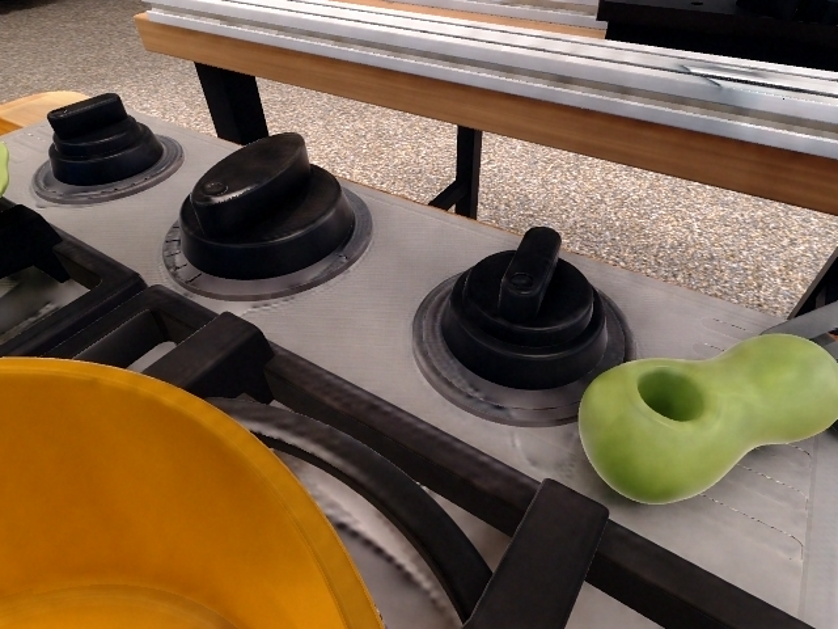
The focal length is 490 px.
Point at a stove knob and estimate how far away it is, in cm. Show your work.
Position in the image: (250, 203)
Endpoints: (183, 253), (335, 177)
Size in pixels = sqrt((335 - 183)^2 + (253 - 177)^2) = 170 px
Physical size: about 4.6 cm
Distance from the camera = focal length * physical size / size in pixels = 490 * 4.6 / 170 = 13.3 cm
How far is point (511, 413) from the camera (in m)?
0.096
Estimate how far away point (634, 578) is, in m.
0.068
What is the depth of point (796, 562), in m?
0.077
